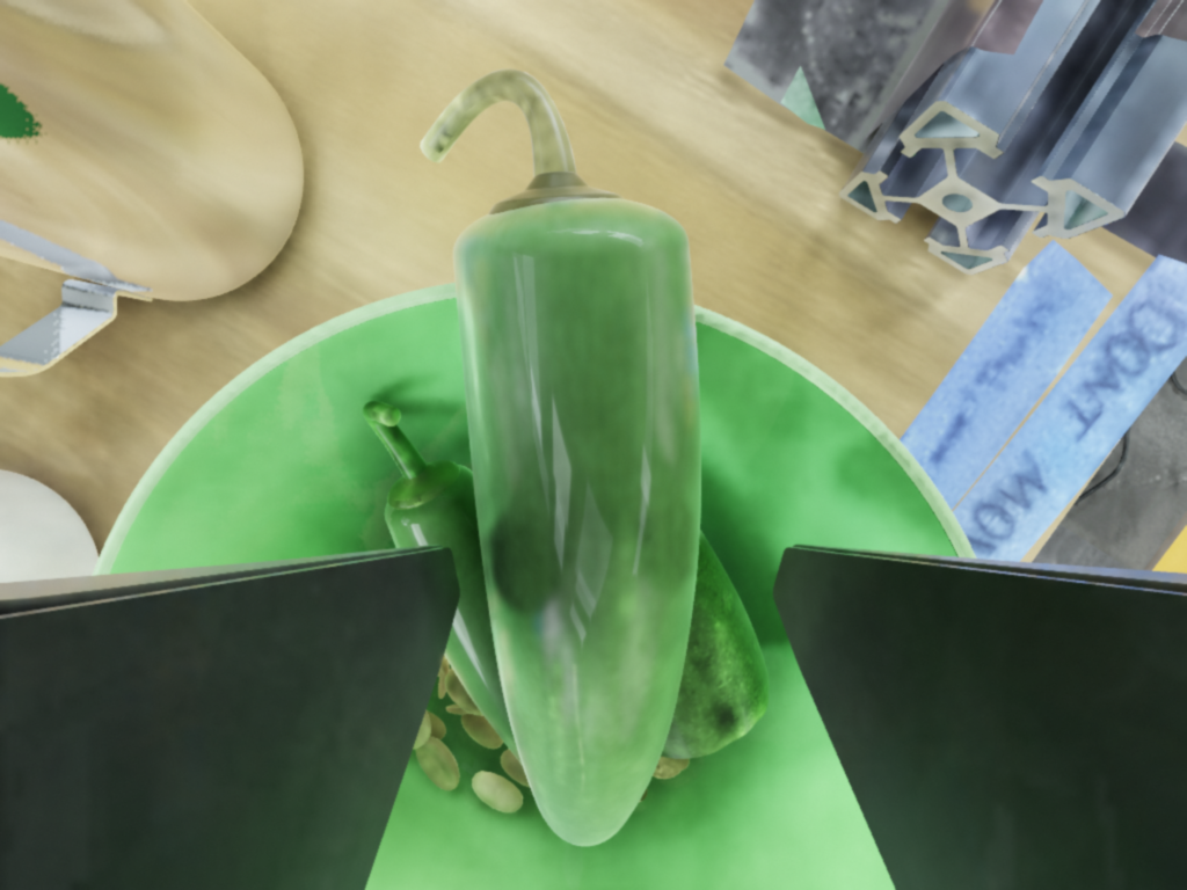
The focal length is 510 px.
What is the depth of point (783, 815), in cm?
11.9
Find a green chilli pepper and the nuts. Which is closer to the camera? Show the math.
Green chilli pepper: at (580, 414), depth ≈ 5.4 cm
Nuts: at (443, 765), depth ≈ 13.5 cm
Compare the depths: 5.4 < 13.5
Closer to the camera: green chilli pepper
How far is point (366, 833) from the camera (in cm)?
5.5
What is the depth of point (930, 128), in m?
0.110
